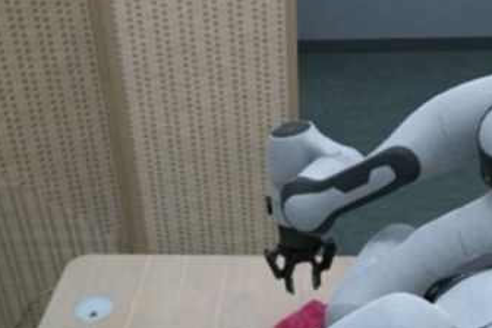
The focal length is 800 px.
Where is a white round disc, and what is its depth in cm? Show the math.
Position in the image: (97, 309)
Edges: (76, 308), (112, 308)
Size in pixels = 112 − 76 = 36 px
Real size ≈ 7.7 cm
Depth = focal length × real size ÷ size in pixels = 800 × 7.7 ÷ 36 = 171.1 cm
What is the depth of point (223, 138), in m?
2.252
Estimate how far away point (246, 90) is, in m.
2.191
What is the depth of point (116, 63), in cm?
207.3
